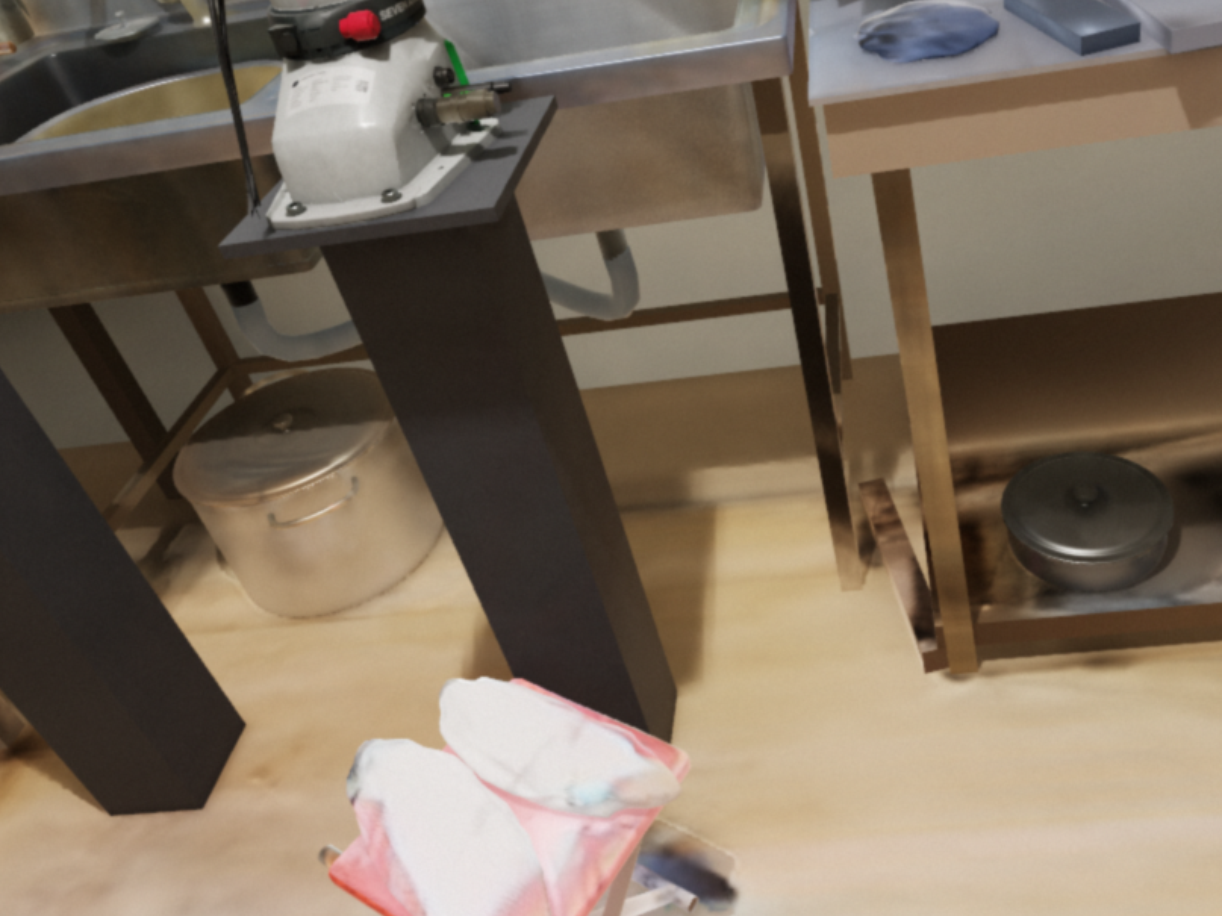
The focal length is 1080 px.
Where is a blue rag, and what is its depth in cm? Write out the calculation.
Location: (913, 29)
Edges: (855, 40), (996, 18)
Apparent size = sqrt((996 - 855)^2 + (40 - 18)^2) = 143 px
Physical size: about 12.4 cm
Depth = focal length * physical size / apparent size = 1080 * 12.4 / 143 = 93.7 cm
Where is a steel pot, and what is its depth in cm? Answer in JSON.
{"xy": [350, 523], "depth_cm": 159.1}
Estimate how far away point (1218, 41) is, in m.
0.831
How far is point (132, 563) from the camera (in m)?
1.315
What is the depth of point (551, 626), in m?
1.163
